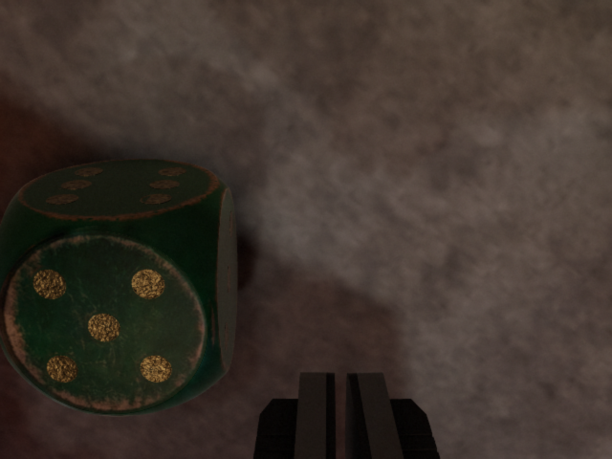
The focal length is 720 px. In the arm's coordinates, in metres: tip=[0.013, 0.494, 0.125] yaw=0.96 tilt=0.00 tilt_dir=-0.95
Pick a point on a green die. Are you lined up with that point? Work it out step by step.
Green die: at (92, 333)
Where the gripper would land: (330, 269)
Gap right in the picture: about -0.053 m
Gap up in the picture: about 0.008 m (measured parallel to the ground, though from here the point appears below the landing spot)
Picture right, in the arm's axes = (cos(yaw), sin(yaw)) = (cos(0.96), sin(0.96)) = (0.574, 0.819)
Picture up, in the arm's axes = (-sin(yaw), cos(yaw)) = (-0.819, 0.574)
Move = gap right * picture right + gap up * picture up = -0.053 * (0.574, 0.819) + 0.008 * (-0.819, 0.574) = (-0.037, -0.039) m
Target = tip + move = (0.013, 0.494) + (-0.037, -0.039) = (-0.024, 0.455) m
Distance to move = sqrt((-0.037)^2 + (-0.039)^2) = 0.054 m
Lined up (within 0.02 m)? 0.054 >= 0.02, so no
